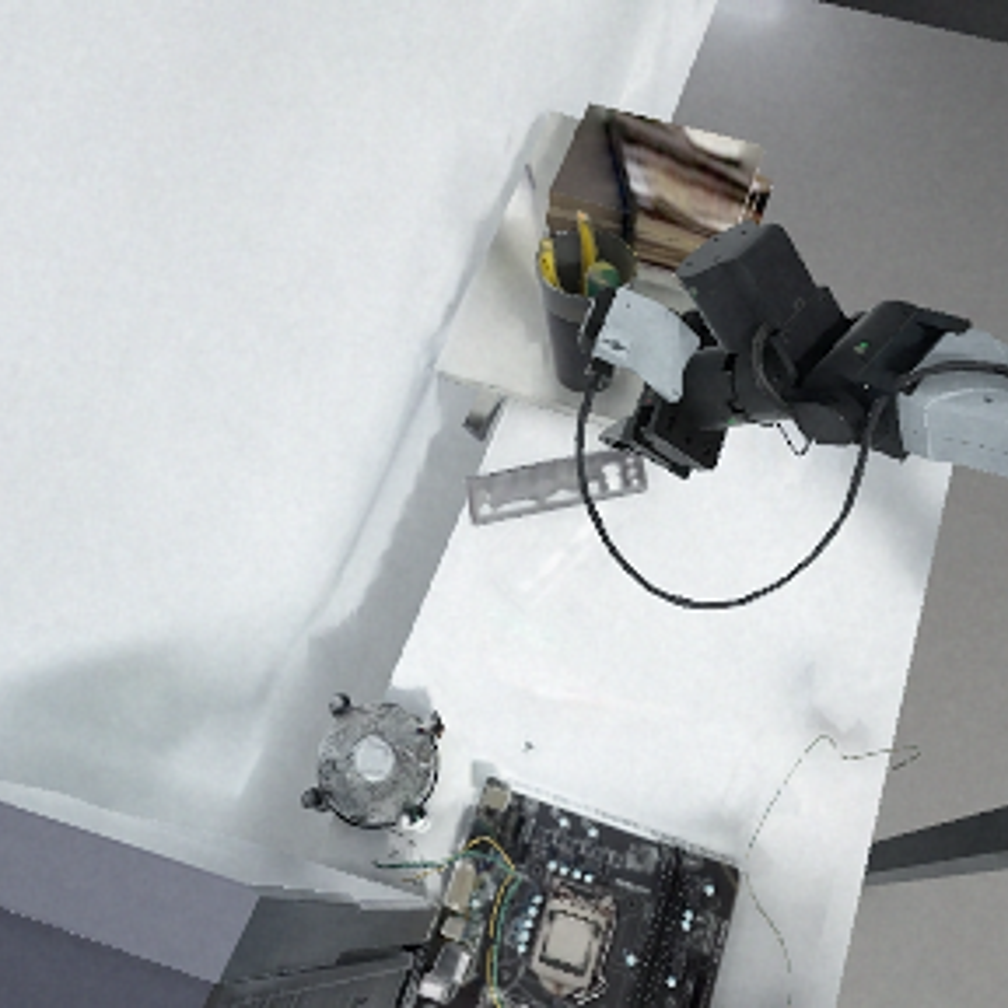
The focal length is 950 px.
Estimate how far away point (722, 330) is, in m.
0.582
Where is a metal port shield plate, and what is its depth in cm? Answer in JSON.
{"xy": [533, 481], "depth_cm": 87.3}
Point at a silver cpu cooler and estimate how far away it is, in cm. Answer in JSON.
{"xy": [379, 736], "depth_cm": 74.0}
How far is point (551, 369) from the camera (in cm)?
90.1
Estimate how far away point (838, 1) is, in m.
2.168
